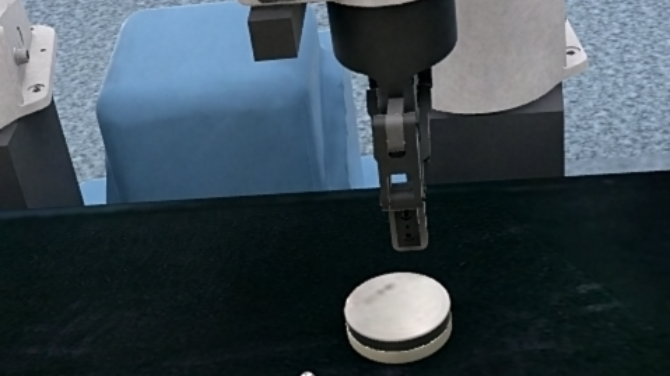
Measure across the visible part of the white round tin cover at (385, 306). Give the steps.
Actual size: about 7.3 cm
Opposite edges: (345, 306), (450, 306)
Apparent size = 450 - 345 = 105 px
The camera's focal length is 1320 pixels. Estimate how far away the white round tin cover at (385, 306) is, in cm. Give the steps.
Distance = focal length * actual size / apparent size = 1320 * 7.3 / 105 = 91.8 cm
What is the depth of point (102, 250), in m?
1.059
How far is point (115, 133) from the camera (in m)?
1.249
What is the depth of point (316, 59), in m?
1.322
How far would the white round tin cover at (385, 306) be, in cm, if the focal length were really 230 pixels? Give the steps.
Distance = focal length * actual size / apparent size = 230 * 7.3 / 105 = 16.0 cm
